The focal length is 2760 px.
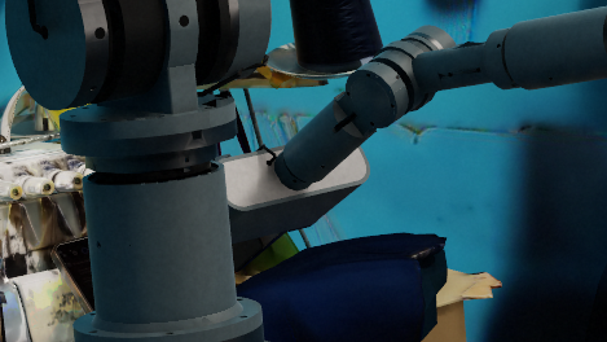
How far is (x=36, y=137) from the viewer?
2.47m

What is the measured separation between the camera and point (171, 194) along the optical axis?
190.3 cm

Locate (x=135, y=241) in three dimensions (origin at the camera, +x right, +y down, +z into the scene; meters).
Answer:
(-0.116, 0.049, 1.907)

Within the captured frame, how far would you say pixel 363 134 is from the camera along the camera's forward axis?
86.58 inches

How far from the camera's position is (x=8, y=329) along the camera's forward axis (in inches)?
95.45

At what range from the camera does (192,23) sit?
188.8cm

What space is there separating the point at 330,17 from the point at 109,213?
0.83m

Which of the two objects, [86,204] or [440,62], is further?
[440,62]

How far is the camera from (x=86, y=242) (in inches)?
97.61

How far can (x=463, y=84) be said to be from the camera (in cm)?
215.6

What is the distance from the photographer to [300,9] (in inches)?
106.80

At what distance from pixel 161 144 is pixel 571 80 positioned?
0.36 metres

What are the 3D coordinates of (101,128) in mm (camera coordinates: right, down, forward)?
(-138, -29, 1888)

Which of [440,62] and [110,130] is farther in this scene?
[440,62]

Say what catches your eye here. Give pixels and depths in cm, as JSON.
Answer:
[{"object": "dark navy thread cone", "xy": [328, 25], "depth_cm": 270.7}, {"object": "navy fabric", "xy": [325, 296], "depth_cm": 247.3}]

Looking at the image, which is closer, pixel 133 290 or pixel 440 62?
pixel 133 290

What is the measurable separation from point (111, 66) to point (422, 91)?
0.34 m

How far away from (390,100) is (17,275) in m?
0.46
